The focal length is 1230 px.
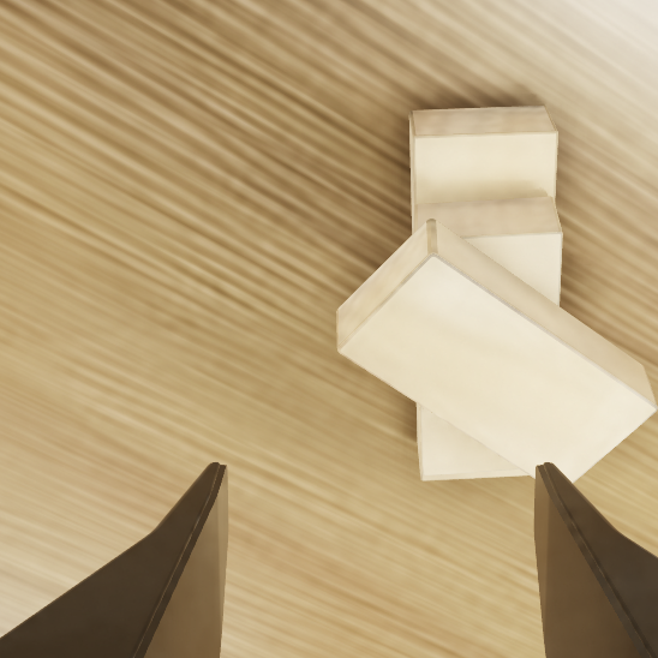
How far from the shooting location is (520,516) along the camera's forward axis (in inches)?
12.83

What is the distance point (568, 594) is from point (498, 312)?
0.256 feet

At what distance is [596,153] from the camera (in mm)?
267

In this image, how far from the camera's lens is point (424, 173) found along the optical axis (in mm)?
254

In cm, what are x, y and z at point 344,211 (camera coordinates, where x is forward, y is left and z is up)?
(27.5, -0.3, 2.6)

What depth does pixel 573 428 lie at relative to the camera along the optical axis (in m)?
0.253

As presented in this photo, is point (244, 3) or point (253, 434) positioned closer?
point (244, 3)

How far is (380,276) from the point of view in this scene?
24.5 cm

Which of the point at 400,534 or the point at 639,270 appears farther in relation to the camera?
the point at 400,534

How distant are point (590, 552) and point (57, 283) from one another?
16.3 centimetres

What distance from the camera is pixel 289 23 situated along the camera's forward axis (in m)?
0.251

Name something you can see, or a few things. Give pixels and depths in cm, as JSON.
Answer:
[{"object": "wooden block", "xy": [484, 369], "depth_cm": 24.5}]

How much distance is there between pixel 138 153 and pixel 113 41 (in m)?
0.026

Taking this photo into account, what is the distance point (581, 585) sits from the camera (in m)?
0.162

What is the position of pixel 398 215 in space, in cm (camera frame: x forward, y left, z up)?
(27.6, -1.6, 2.5)

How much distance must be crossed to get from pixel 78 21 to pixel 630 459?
0.173 m

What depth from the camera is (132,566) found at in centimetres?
15.8
